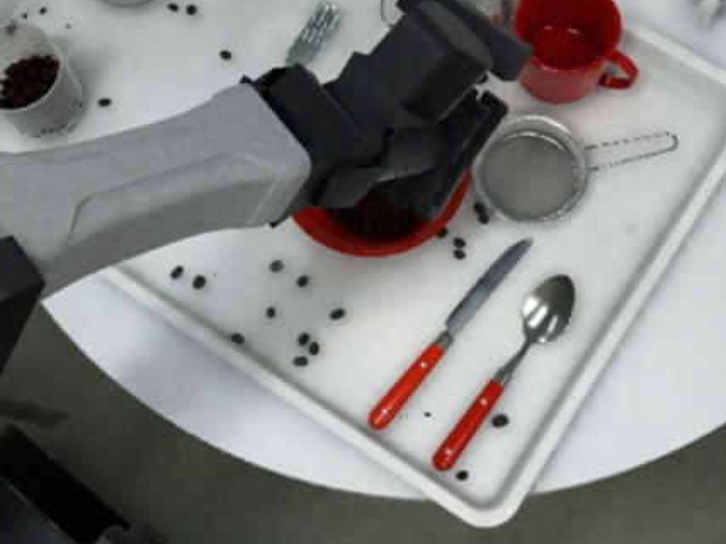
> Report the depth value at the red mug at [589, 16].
39.6 inches
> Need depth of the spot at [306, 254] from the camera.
39.7 inches
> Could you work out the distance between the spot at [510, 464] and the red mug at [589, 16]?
15.6 inches
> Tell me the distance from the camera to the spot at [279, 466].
38.1 inches
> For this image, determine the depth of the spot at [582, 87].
39.1 inches
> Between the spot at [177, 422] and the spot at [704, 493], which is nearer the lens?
the spot at [177, 422]
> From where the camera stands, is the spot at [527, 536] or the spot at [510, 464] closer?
the spot at [510, 464]
